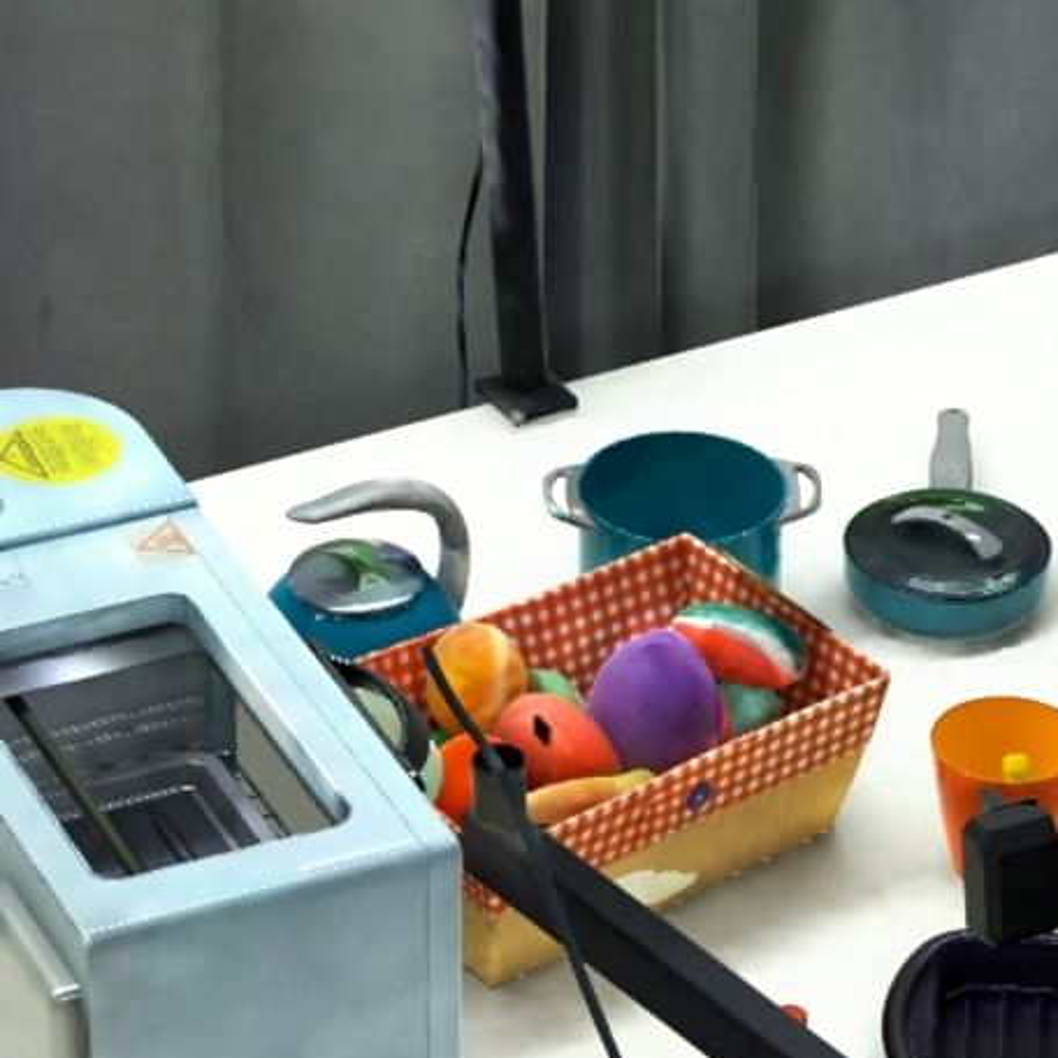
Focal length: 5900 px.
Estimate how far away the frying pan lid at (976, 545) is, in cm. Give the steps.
True span ~ 11.4 cm
Edge pixels: (842, 545), (1052, 545)
Span in pixels = 1052 - 842 = 210 px
Depth = focal length * true span / span in pixels = 5900 * 11.4 / 210 = 320.3 cm
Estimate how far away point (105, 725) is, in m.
2.856
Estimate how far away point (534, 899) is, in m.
2.355
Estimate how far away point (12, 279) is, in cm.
374.7
